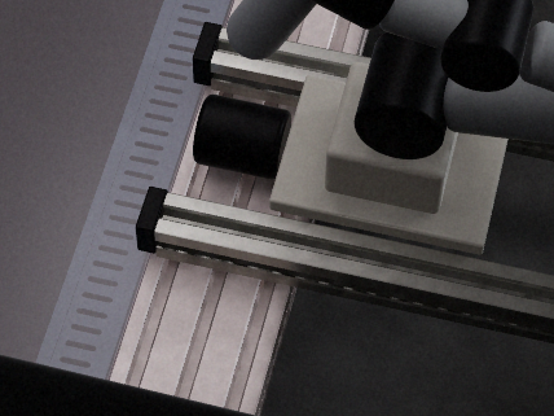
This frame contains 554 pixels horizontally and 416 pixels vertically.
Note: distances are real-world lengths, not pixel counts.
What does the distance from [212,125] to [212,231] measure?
0.216 ft

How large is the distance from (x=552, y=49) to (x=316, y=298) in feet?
3.52

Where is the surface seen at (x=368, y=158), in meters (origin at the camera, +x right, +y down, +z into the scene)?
(0.053, -0.028, 1.111)

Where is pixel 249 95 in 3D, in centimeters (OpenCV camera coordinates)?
(-1.8, -7.2, 123.2)

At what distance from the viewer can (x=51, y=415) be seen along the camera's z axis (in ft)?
1.41

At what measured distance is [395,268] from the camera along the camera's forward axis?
45.09 inches

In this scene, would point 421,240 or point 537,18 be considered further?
point 537,18

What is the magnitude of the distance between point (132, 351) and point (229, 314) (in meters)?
0.06

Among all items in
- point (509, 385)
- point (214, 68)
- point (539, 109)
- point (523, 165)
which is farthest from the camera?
point (523, 165)

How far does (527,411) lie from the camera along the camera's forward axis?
198.2 cm

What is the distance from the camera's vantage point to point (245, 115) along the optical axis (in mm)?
1166

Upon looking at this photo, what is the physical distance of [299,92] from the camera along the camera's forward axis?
1.23 metres

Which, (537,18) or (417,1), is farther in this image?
(537,18)

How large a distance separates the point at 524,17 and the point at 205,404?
600mm

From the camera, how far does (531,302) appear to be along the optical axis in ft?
3.69

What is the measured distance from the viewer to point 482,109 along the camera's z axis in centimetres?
107.1

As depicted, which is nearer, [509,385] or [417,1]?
[417,1]

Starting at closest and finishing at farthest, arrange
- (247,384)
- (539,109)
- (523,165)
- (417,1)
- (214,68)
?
(417,1) → (539,109) → (247,384) → (214,68) → (523,165)

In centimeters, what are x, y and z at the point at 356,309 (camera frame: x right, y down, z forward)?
(8.4, 10.7, 204.4)

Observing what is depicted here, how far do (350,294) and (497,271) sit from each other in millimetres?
89

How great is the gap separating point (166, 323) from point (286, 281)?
0.249ft

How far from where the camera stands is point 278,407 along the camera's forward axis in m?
1.98

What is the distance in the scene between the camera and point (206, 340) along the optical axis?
1144 millimetres
